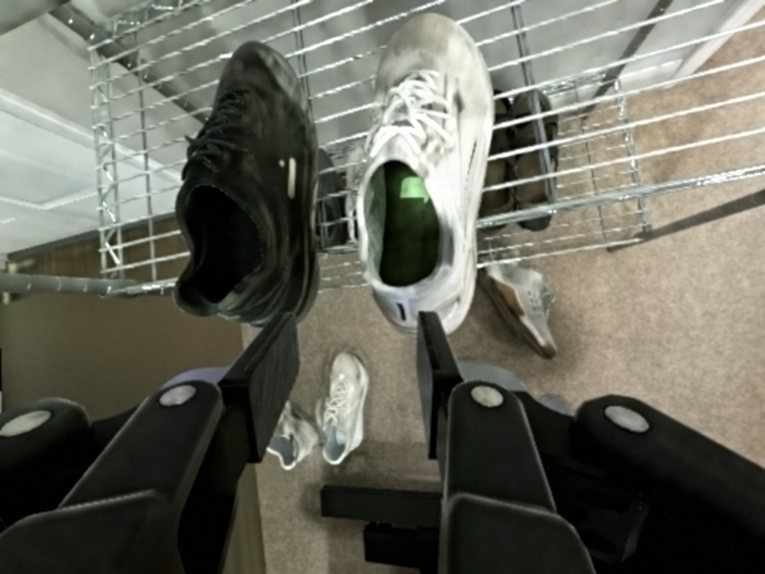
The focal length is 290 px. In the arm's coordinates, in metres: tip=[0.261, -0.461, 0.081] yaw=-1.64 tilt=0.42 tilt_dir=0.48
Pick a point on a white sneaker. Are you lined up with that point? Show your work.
White sneaker: at (450, 142)
Spot straight below the gripper: (410, 318)
Gap right in the image: about 0.032 m
Gap up in the image: about 0.130 m
Image right, in the arm's axes = (cos(yaw), sin(yaw)) = (cos(-1.64), sin(-1.64)) = (-0.069, -0.998)
Image up, in the arm's axes = (-sin(yaw), cos(yaw)) = (0.998, -0.069)
Move = gap right * image right + gap up * image up = 0.032 * (-0.069, -0.998) + 0.130 * (0.998, -0.069) = (0.128, -0.041) m
Goal = tip + move = (0.261, -0.461) + (0.128, -0.041) = (0.389, -0.502) m
Length of the move = sqrt(0.128^2 + (-0.041)^2) = 0.134 m
Lined up (within 0.02 m)? 0.134 >= 0.02, so no
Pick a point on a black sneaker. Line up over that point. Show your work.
Black sneaker: at (244, 253)
Spot straight below the gripper: (410, 318)
Gap right in the image: about -0.183 m
Gap up in the image: about 0.066 m
Image right, in the arm's axes = (cos(yaw), sin(yaw)) = (cos(-1.64), sin(-1.64)) = (-0.069, -0.998)
Image up, in the arm's axes = (-sin(yaw), cos(yaw)) = (0.998, -0.069)
Move = gap right * image right + gap up * image up = -0.183 * (-0.069, -0.998) + 0.066 * (0.998, -0.069) = (0.078, 0.178) m
Goal = tip + move = (0.261, -0.461) + (0.078, 0.178) = (0.339, -0.283) m
Length of the move = sqrt(0.078^2 + 0.178^2) = 0.194 m
Lined up before moving (within 0.02 m)? 0.194 >= 0.02, so no
